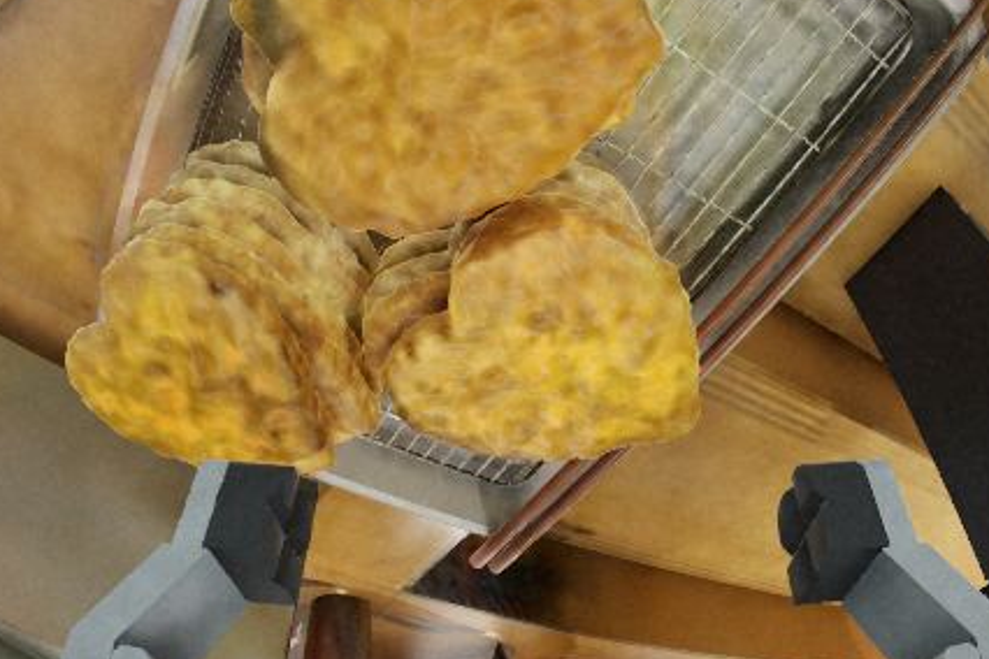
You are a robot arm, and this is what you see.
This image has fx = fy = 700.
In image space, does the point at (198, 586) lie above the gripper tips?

no

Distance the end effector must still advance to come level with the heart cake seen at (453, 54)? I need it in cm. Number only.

13.3

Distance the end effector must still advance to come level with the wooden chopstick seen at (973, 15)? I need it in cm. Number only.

18.9

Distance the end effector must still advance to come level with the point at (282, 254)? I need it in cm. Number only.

14.9

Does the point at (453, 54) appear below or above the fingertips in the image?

above

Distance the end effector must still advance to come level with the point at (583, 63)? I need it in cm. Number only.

13.3

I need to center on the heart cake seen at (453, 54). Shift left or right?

left

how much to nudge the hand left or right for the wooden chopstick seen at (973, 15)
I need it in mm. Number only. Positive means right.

176

